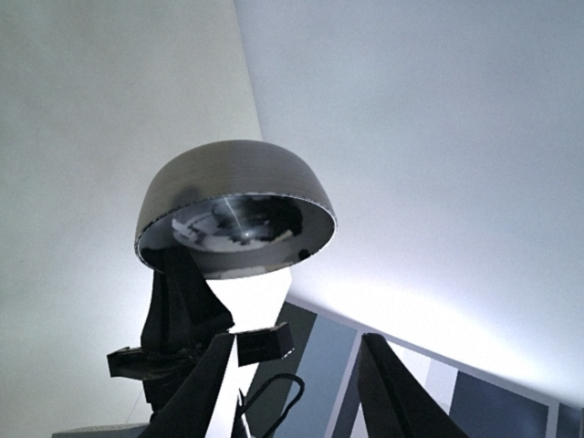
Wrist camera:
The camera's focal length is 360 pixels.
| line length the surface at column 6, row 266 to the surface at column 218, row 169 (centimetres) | 26.2 |
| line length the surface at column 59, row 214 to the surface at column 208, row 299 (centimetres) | 19.6 |
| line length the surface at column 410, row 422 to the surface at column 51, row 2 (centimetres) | 37.0 |
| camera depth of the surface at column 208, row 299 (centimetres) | 28.7 |
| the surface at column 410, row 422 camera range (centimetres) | 7.6 |
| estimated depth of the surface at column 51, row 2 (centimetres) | 28.4 |
